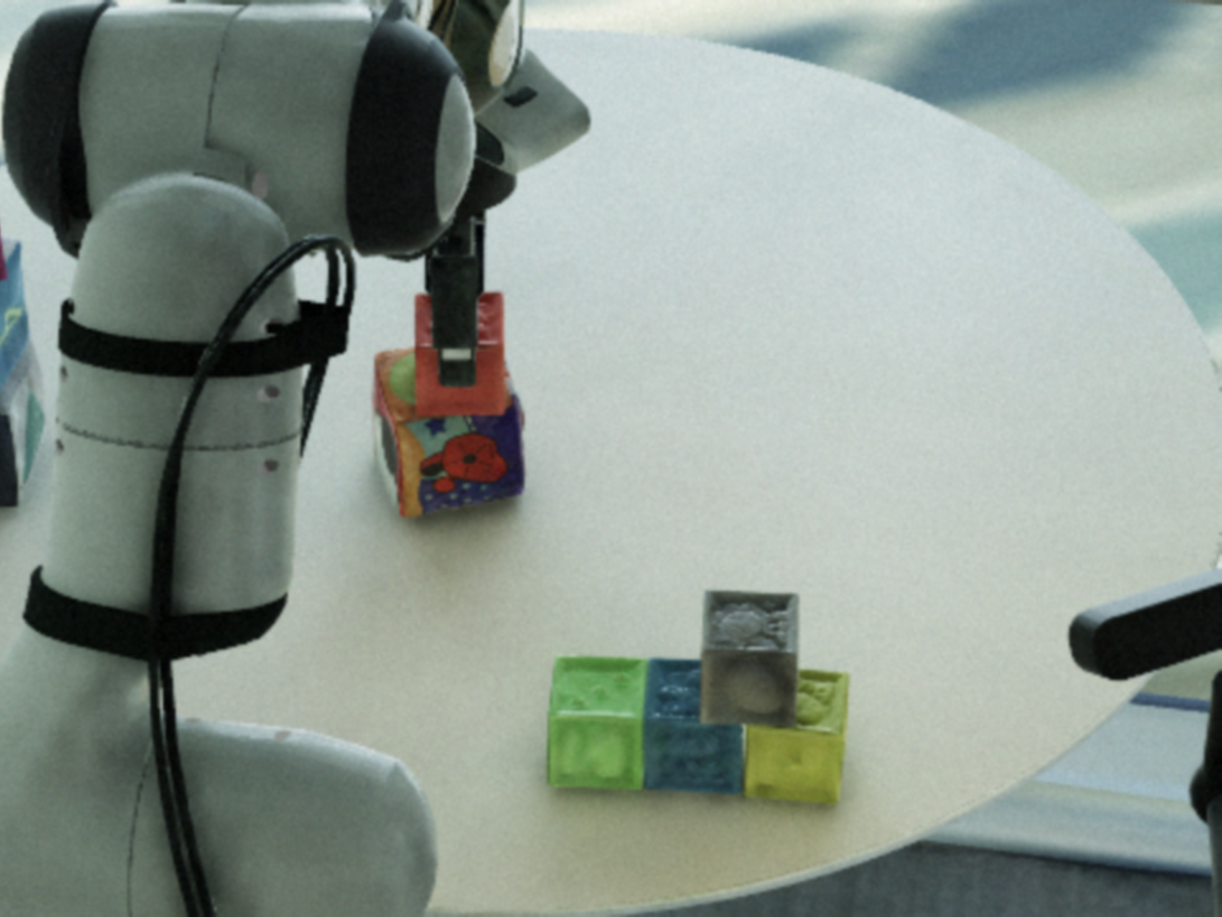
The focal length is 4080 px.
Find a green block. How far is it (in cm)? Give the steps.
Location: (609, 704)
Opposite edges: (594, 786), (599, 657)
Apparent span = √((599 - 594)² + (786 - 657)²) = 129 px
Physical span ≈ 7.4 cm
Distance from the camera = focal length × physical span / apparent span = 4080 × 7.4 / 129 = 234.0 cm
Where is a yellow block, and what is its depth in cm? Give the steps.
Location: (795, 750)
Opposite edges: (746, 729), (845, 738)
Apparent span = √((845 - 746)² + (738 - 729)²) = 99 px
Physical span ≈ 5.6 cm
Distance from the camera = focal length × physical span / apparent span = 4080 × 5.6 / 99 = 230.8 cm
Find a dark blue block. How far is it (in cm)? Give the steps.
Location: (673, 724)
Opposite edges: (693, 660), (693, 792)
Apparent span = 792 - 660 = 132 px
Physical span ≈ 7.5 cm
Distance from the camera = focal length × physical span / apparent span = 4080 × 7.5 / 132 = 231.8 cm
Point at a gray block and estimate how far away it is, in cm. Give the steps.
Location: (765, 676)
Opposite edges: (749, 590), (749, 725)
Apparent span = 725 - 590 = 135 px
Physical span ≈ 7.6 cm
Distance from the camera = focal length × physical span / apparent span = 4080 × 7.6 / 135 = 229.7 cm
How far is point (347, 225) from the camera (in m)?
1.845
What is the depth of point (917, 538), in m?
2.514
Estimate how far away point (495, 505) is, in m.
2.552
